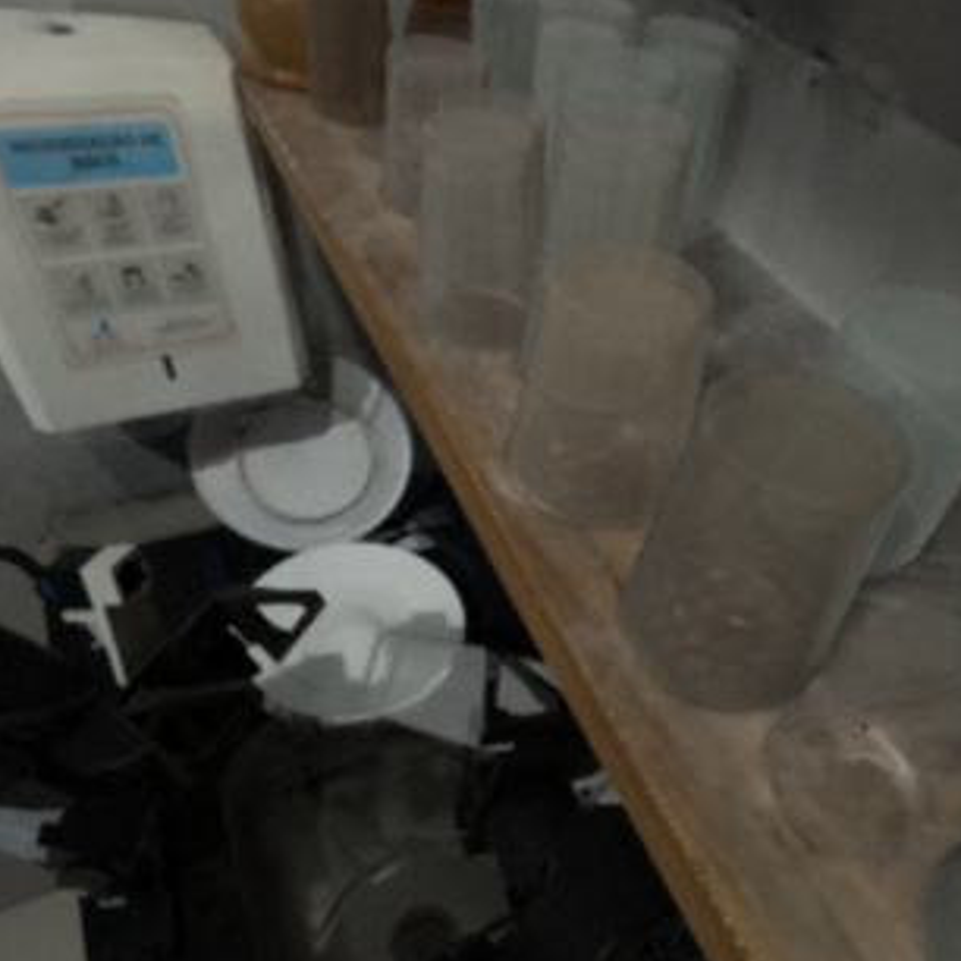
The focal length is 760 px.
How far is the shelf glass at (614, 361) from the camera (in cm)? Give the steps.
True span: about 12.7 cm
Opposite edges: (581, 523), (639, 245)
Apparent span = sqrt((639 - 581)^2 + (523 - 245)^2) = 284 px
Depth = focal length * true span / apparent span = 760 * 12.7 / 284 = 34.0 cm
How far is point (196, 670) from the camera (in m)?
0.513
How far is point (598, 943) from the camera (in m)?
0.312
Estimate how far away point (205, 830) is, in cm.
81.8
